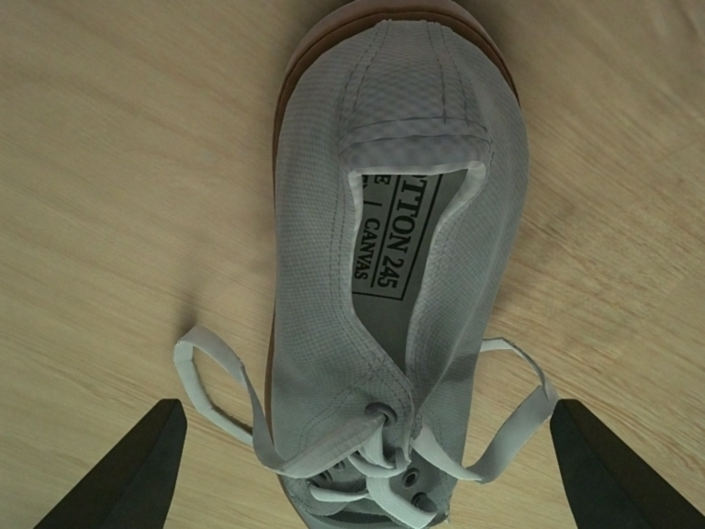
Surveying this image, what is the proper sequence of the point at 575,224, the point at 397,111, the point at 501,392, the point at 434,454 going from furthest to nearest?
the point at 501,392
the point at 575,224
the point at 434,454
the point at 397,111

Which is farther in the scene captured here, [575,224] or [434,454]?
[575,224]

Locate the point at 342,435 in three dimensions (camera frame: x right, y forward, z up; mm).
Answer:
(-3, 123, -46)

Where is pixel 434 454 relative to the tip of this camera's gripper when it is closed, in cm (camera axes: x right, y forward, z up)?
(2.0, 2.7, -2.1)

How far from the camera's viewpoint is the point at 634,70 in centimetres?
13.2

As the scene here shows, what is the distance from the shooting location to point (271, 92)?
138 mm

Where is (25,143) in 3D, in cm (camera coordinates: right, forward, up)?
(-10.6, 14.9, 3.9)

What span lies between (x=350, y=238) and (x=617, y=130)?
0.10 metres

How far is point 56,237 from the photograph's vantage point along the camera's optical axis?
0.17m

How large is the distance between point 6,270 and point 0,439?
0.13 meters

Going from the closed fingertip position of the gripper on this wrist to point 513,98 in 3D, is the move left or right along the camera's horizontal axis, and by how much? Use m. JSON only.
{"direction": "right", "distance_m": 0.030}

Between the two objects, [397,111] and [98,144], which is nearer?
[397,111]

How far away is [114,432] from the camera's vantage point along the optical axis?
24.6 cm

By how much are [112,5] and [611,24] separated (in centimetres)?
13.6

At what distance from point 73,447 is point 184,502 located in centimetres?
7.8

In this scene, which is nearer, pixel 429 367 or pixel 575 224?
pixel 429 367

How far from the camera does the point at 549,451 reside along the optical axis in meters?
0.25

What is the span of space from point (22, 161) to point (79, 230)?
0.094ft

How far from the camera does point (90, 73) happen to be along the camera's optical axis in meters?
0.14

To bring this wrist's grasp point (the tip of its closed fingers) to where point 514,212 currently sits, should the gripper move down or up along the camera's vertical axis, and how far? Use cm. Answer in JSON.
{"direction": "up", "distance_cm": 4.7}

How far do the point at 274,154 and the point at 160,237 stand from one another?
7.1 cm

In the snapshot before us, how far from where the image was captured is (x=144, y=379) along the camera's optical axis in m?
0.22

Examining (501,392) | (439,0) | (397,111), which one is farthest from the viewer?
(501,392)

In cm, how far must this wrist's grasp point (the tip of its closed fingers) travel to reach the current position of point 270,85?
9.6

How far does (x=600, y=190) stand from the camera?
156mm

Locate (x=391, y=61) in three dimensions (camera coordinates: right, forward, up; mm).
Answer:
(6, 73, 32)

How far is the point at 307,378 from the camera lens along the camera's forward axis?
13.1cm
